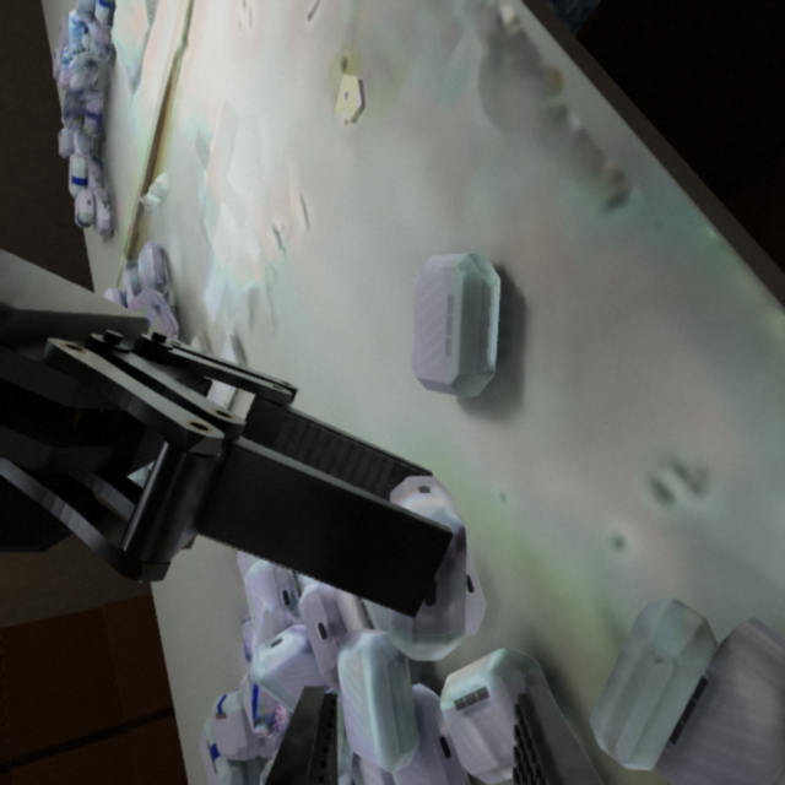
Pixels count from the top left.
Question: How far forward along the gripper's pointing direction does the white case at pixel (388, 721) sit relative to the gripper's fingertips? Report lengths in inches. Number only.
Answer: 5.0

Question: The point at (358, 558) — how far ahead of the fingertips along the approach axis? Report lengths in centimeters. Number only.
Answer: 1.2

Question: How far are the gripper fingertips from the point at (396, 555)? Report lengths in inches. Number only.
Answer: 1.6

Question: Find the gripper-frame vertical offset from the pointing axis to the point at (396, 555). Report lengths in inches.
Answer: 1.5 up

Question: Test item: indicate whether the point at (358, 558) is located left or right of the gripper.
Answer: left

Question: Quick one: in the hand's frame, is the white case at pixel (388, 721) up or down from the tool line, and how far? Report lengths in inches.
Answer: 3.1 down

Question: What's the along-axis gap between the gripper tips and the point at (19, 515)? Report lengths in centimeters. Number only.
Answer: 3.6

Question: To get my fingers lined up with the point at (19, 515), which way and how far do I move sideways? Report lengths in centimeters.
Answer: 11.2 left

